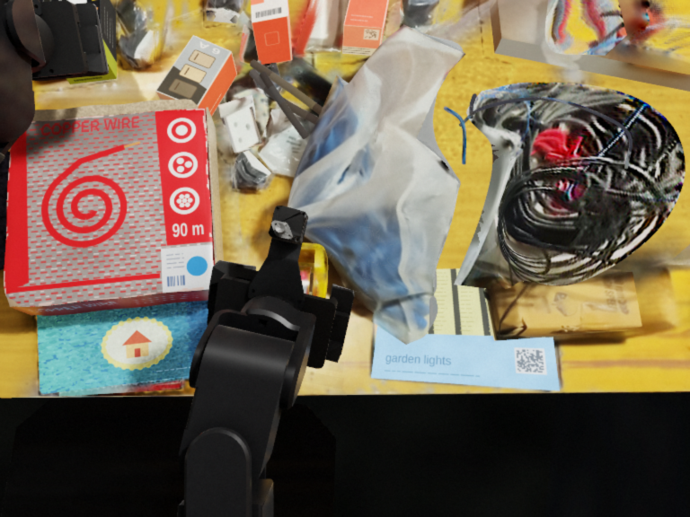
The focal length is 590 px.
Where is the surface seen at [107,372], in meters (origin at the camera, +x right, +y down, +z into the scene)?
(-0.265, 0.127, 0.662)

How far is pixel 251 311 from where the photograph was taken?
1.487 feet

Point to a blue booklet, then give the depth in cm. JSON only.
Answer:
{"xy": [86, 356], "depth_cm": 66.6}

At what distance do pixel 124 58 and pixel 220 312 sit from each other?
47.0 centimetres

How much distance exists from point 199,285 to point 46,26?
286mm

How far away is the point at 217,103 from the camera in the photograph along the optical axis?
753 mm

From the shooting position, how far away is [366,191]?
611mm

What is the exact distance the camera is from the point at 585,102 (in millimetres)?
650

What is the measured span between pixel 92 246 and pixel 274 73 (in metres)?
0.29

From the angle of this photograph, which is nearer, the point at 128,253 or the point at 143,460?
the point at 128,253

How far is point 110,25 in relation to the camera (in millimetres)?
755

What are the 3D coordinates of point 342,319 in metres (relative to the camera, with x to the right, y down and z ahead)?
(-0.002, 0.054, 0.525)

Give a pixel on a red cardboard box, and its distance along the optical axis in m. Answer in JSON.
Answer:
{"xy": [104, 235], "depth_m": 0.648}

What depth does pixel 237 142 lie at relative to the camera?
0.72 metres

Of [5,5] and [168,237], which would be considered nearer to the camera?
[5,5]

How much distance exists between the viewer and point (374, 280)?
65.0 cm

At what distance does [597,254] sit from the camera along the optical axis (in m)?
0.61

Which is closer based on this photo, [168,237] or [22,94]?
[22,94]

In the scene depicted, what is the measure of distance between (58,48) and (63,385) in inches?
13.94
